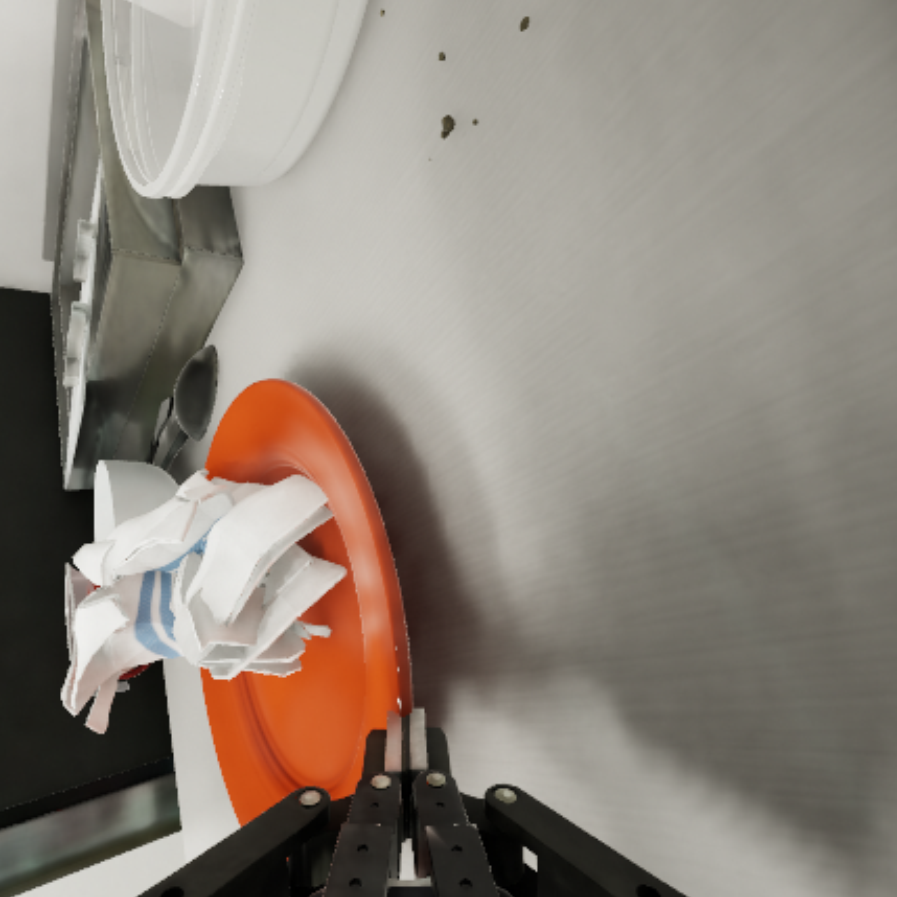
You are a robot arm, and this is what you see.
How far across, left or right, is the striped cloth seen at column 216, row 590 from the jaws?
8.3 cm left
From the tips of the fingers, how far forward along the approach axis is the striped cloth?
5.0 cm
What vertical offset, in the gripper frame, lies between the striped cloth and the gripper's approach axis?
3.6 cm up
